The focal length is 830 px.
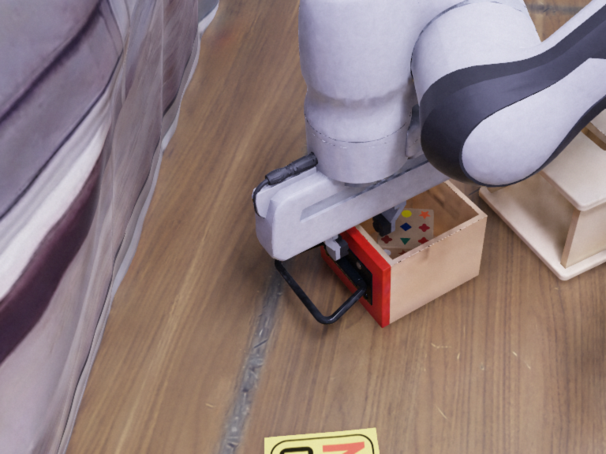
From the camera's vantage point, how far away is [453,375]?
2.540ft

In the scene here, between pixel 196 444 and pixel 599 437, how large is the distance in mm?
355

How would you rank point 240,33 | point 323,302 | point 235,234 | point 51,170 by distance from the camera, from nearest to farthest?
point 51,170, point 323,302, point 235,234, point 240,33

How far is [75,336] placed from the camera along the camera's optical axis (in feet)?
2.103

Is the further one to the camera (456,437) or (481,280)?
(481,280)

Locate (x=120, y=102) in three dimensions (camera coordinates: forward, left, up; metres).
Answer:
(0.714, 0.158, 0.108)

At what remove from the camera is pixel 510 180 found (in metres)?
0.568

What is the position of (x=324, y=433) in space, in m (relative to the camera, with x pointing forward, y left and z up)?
(0.739, -0.019, -0.185)

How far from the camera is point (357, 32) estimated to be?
22.67 inches

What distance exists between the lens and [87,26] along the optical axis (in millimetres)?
606

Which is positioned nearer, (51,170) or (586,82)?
(586,82)

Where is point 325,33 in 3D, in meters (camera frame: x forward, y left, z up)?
(0.583, -0.016, 0.137)

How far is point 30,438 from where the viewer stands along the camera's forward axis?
578 millimetres

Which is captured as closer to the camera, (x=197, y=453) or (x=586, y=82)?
(x=586, y=82)

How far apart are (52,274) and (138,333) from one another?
0.252 metres

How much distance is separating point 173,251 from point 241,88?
289mm

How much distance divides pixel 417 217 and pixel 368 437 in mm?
229

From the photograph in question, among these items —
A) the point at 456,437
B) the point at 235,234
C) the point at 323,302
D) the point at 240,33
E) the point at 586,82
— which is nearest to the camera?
the point at 586,82

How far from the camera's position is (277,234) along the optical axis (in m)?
0.697

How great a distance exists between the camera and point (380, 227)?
2.601 feet

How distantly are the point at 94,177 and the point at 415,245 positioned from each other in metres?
0.329

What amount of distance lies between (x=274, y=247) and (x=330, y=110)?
5.38 inches

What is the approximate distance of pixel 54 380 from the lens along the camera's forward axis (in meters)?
0.599
